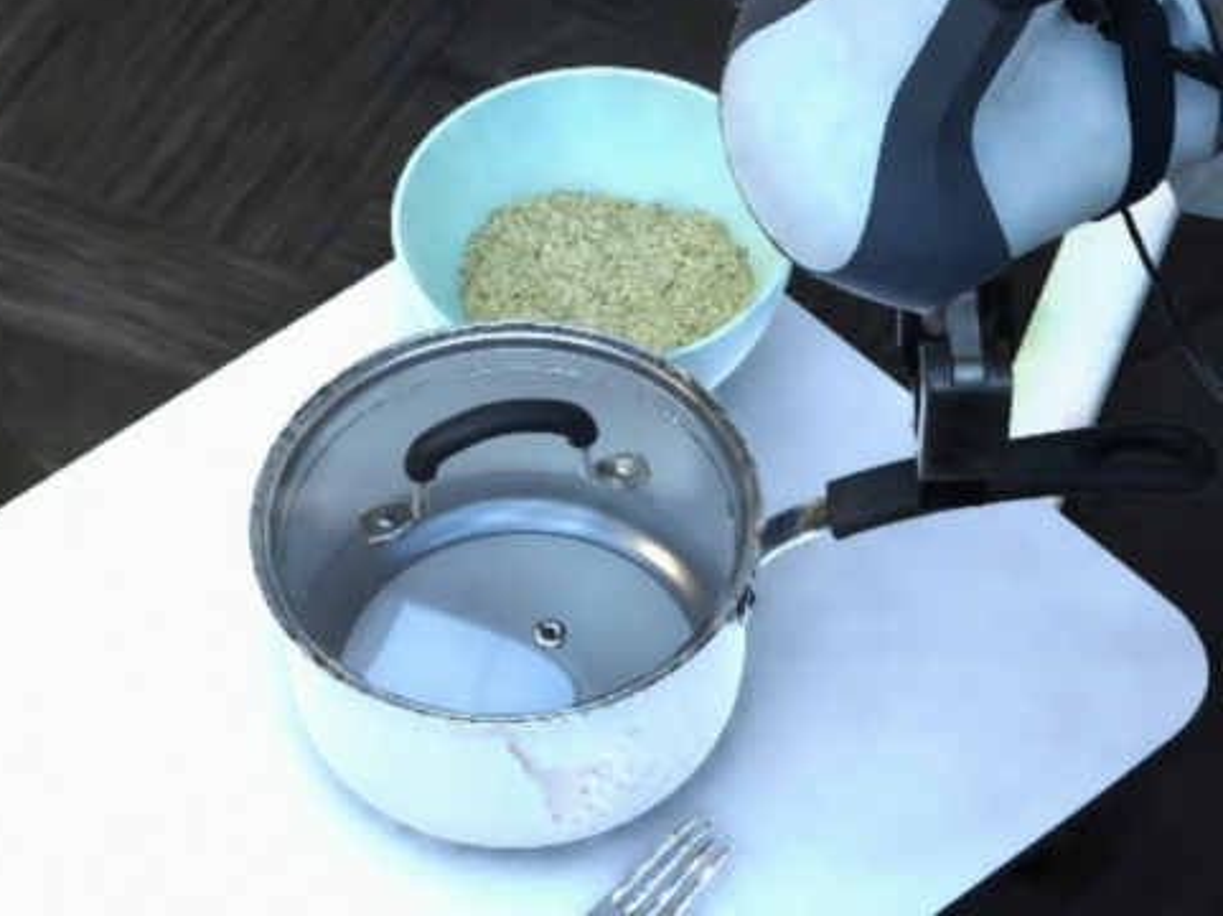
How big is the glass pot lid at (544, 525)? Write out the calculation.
Physical size ≈ 16.8 cm
Edge pixels: (261, 525), (754, 525)
Size in the image = 754 - 261 = 493 px
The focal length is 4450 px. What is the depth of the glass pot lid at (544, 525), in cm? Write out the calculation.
Distance = focal length · physical size / size in the image = 4450 · 16.8 / 493 = 151.6 cm
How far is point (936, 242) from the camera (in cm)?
114.7
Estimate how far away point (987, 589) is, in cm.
160.5
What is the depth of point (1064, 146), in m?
1.155
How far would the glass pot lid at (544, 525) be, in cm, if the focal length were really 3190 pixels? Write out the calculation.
Distance = focal length · physical size / size in the image = 3190 · 16.8 / 493 = 108.7 cm
